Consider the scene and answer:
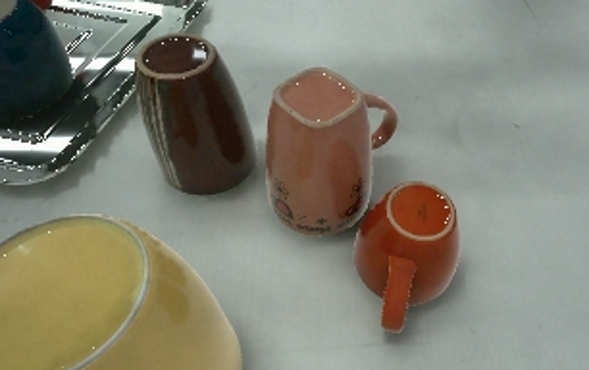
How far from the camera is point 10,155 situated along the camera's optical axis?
1.026 ft

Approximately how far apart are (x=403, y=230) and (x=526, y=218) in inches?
4.96

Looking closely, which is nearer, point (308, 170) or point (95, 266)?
point (95, 266)

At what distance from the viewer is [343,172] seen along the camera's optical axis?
0.707 feet

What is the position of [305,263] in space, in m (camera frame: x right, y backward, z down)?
(0.009, -0.247, 0.049)

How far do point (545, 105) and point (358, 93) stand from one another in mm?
230

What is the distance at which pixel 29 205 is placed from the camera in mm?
287

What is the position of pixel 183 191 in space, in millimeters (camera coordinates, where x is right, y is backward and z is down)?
(-70, -282, 5)

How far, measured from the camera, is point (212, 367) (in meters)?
0.168

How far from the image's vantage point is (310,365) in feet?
0.694

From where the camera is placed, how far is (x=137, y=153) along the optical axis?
1.016 ft

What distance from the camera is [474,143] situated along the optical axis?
0.978ft

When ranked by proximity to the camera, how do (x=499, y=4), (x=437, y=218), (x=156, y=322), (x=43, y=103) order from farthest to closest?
(x=499, y=4)
(x=43, y=103)
(x=437, y=218)
(x=156, y=322)

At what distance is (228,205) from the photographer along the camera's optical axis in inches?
10.91

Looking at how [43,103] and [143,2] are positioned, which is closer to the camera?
[43,103]

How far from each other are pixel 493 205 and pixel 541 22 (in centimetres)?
28.8

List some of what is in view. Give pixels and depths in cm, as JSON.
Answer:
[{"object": "yellow mug", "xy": [135, 369], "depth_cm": 13.2}, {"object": "pink mug", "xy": [332, 151], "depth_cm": 20.3}, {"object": "small red cup", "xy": [418, 212], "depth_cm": 20.0}, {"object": "brown mug", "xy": [176, 72], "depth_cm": 22.5}]

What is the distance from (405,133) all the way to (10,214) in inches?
10.68
